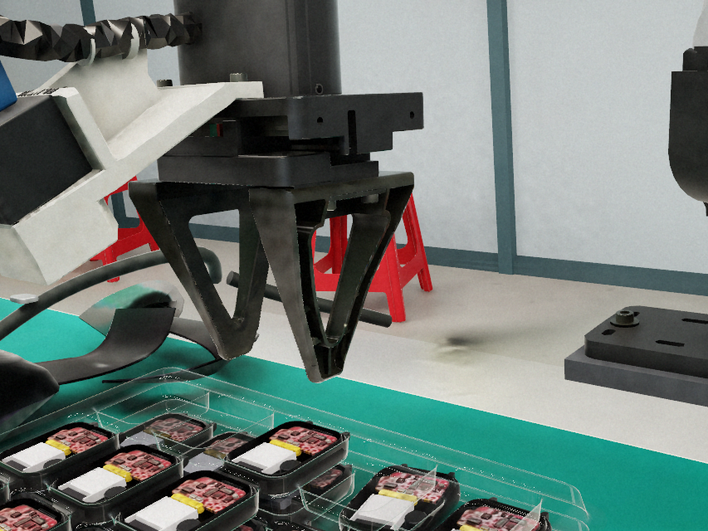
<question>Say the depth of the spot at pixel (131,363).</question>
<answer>About 500 mm from the camera.</answer>
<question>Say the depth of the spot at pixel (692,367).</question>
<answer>About 429 mm from the camera.</answer>
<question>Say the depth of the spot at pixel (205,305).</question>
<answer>About 326 mm from the camera.</answer>
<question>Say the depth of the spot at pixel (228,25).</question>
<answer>About 275 mm from the camera.</answer>
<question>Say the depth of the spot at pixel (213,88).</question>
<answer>About 262 mm from the camera.</answer>
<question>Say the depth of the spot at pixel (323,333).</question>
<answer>About 298 mm from the camera.</answer>
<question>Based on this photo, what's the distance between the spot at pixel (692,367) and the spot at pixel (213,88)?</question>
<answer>roughly 291 mm</answer>
